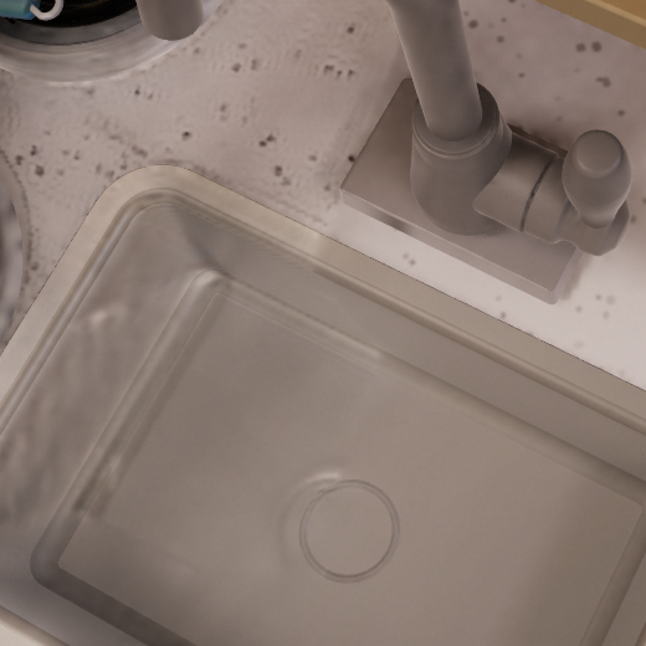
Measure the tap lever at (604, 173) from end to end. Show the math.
Actual span ≈ 2.3 cm
Edge pixels: (567, 196), (629, 158)
Apparent span = √((629 - 567)² + (196 - 158)²) = 73 px
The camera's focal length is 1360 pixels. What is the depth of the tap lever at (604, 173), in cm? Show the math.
Depth = focal length · actual span / apparent span = 1360 · 2.3 / 73 = 42.8 cm
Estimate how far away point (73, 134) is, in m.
0.532
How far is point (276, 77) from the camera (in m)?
0.533
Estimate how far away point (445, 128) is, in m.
0.428
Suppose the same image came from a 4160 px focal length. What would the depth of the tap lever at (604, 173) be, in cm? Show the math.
Depth = focal length · actual span / apparent span = 4160 · 2.3 / 73 = 131.1 cm
